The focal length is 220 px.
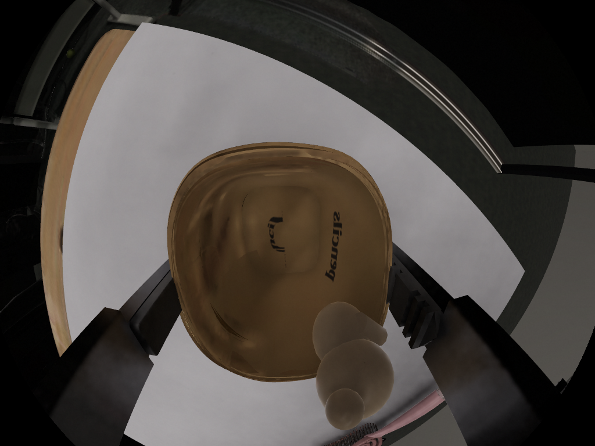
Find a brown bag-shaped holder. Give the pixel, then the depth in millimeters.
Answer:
(262, 226), 122 millimeters

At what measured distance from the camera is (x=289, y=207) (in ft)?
0.396

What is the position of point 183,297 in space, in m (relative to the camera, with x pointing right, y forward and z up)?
(-0.033, 0.055, -0.022)

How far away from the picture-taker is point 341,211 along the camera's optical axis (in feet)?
0.298

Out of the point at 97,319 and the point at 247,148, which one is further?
the point at 247,148

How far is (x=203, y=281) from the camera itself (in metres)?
0.070

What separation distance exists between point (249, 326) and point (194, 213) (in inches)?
2.19

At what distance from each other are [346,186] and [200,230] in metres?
0.051

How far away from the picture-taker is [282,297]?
0.355 feet

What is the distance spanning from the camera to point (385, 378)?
0.039m

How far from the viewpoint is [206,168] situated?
0.047 m

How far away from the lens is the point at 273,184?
0.113 metres

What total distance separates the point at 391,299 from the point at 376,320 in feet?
0.037

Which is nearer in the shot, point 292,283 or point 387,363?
point 387,363

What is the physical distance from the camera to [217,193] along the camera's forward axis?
7.4 cm

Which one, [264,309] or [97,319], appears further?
[264,309]

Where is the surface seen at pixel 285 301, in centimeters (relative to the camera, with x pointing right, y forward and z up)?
(-0.6, 10.5, -4.0)

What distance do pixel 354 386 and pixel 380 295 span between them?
0.095ft

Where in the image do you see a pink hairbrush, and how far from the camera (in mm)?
(404, 420), 163 mm
